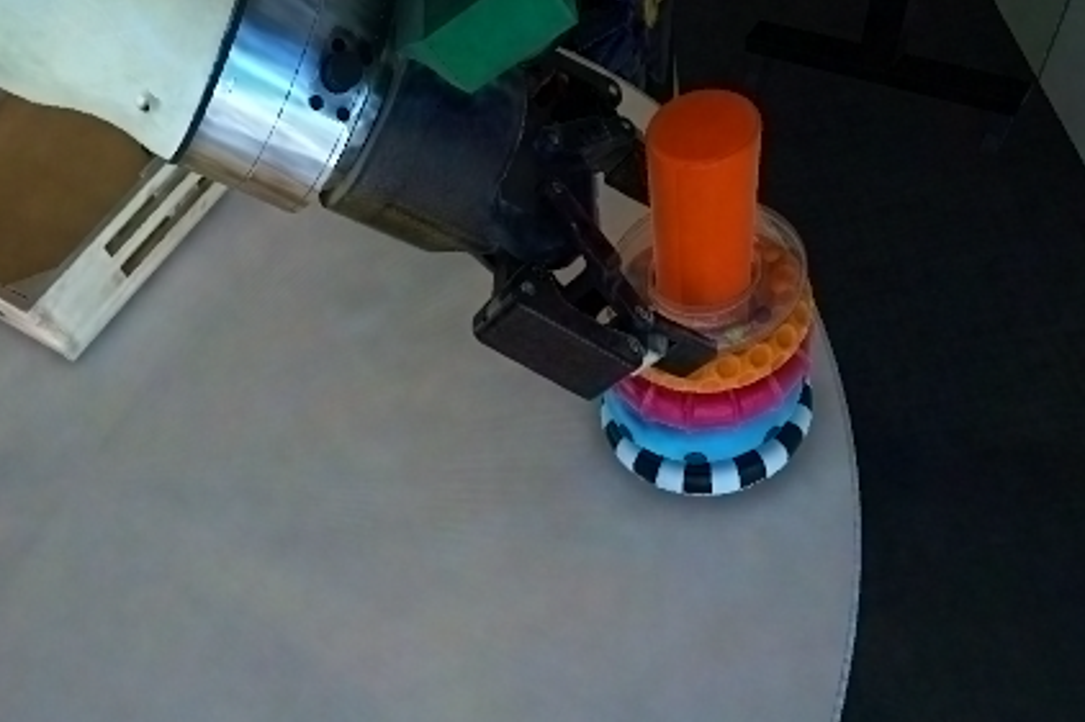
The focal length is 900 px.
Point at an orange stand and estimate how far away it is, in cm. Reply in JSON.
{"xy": [700, 165], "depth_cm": 31.4}
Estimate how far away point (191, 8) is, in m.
0.255
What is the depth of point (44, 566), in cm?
55.0
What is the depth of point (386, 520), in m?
0.505
